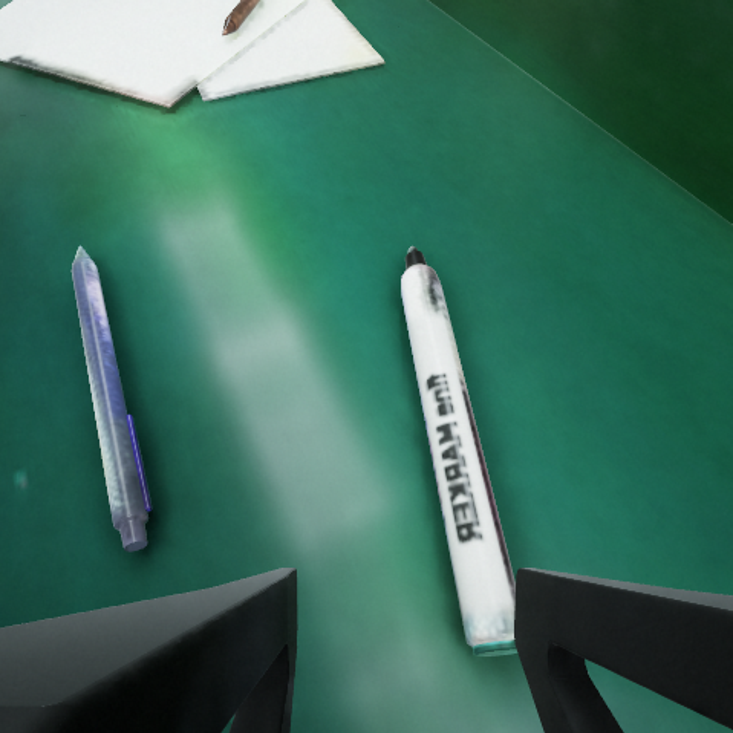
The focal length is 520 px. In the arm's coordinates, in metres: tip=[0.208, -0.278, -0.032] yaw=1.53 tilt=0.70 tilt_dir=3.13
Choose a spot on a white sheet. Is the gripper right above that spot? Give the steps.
White sheet: at (283, 49)
Going straight down, the gripper lands at: (387, 650)
Gap right in the image ≈ -0.053 m
Gap up in the image ≈ 0.361 m
Image right, in the arm's axes = (cos(yaw), sin(yaw)) = (cos(1.53), sin(1.53)) = (0.041, 0.999)
Image up, in the arm's axes = (-sin(yaw), cos(yaw)) = (-0.999, 0.041)
Move = gap right × image right + gap up × image up = -0.053 × (0.041, 0.999) + 0.361 × (-0.999, 0.041) = (-0.363, -0.038) m
Target = tip + move = (0.208, -0.278) + (-0.363, -0.038) = (-0.155, -0.316) m
Distance to move = √((-0.363)² + (-0.038)²) = 0.365 m
Lined up (within 0.02 m)? 0.365 ≥ 0.02, so no
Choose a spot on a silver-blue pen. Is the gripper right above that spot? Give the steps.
Silver-blue pen: at (129, 524)
Going straight down, the gripper lands at: (387, 650)
Gap right in the image ≈ -0.077 m
Gap up in the image ≈ 0.034 m
Image right, in the arm's axes = (cos(yaw), sin(yaw)) = (cos(1.53), sin(1.53)) = (0.041, 0.999)
Image up, in the arm's axes = (-sin(yaw), cos(yaw)) = (-0.999, 0.041)
Move = gap right × image right + gap up × image up = -0.077 × (0.041, 0.999) + 0.034 × (-0.999, 0.041) = (-0.037, -0.076) m
Target = tip + move = (0.208, -0.278) + (-0.037, -0.076) = (0.171, -0.354) m
Distance to move = √((-0.037)² + (-0.076)²) = 0.085 m
Lined up (within 0.02 m)? 0.085 ≥ 0.02, so no
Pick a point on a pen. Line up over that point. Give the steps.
Pen: at (230, 23)
Going straight down, the gripper lands at: (387, 650)
Gap right in the image ≈ -0.088 m
Gap up in the image ≈ 0.374 m
Image right, in the arm's axes = (cos(yaw), sin(yaw)) = (cos(1.53), sin(1.53)) = (0.041, 0.999)
Image up, in the arm's axes = (-sin(yaw), cos(yaw)) = (-0.999, 0.041)
Move = gap right × image right + gap up × image up = -0.088 × (0.041, 0.999) + 0.374 × (-0.999, 0.041) = (-0.377, -0.073) m
Target = tip + move = (0.208, -0.278) + (-0.377, -0.073) = (-0.169, -0.351) m
Distance to move = √((-0.377)² + (-0.073)²) = 0.384 m
Lined up to begin with (within 0.02 m)? 0.384 ≥ 0.02, so no
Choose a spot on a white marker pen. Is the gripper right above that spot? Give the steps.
White marker pen: at (423, 289)
Going straight down, the gripper lands at: (387, 650)
Gap right in the image ≈ 0.019 m
Gap up in the image ≈ 0.124 m
Image right, in the arm's axes = (cos(yaw), sin(yaw)) = (cos(1.53), sin(1.53)) = (0.041, 0.999)
Image up, in the arm's axes = (-sin(yaw), cos(yaw)) = (-0.999, 0.041)
Move = gap right × image right + gap up × image up = 0.019 × (0.041, 0.999) + 0.124 × (-0.999, 0.041) = (-0.123, 0.024) m
Target = tip + move = (0.208, -0.278) + (-0.123, 0.024) = (0.085, -0.254) m
Distance to move = √((-0.123)² + 0.024²) = 0.125 m
Lined up (within 0.02 m)? 0.125 ≥ 0.02, so no
